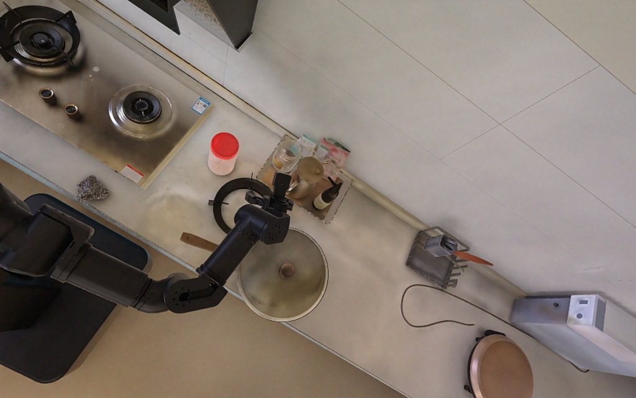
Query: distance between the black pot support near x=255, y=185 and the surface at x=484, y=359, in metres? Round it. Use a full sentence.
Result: From the black pot support near x=255, y=185 to the surface at x=484, y=359 it is 1.2 m.
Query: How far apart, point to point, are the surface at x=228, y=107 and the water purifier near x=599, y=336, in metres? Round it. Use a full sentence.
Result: A string stretched from the surface at x=228, y=107 to the water purifier near x=599, y=336 would measure 1.7 m.
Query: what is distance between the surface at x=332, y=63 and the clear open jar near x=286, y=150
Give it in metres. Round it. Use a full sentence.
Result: Measured point to point, the surface at x=332, y=63 and the clear open jar near x=286, y=150 are 0.5 m apart.
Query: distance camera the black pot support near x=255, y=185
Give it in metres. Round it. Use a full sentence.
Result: The range from the camera to the black pot support near x=255, y=185 is 1.3 m.
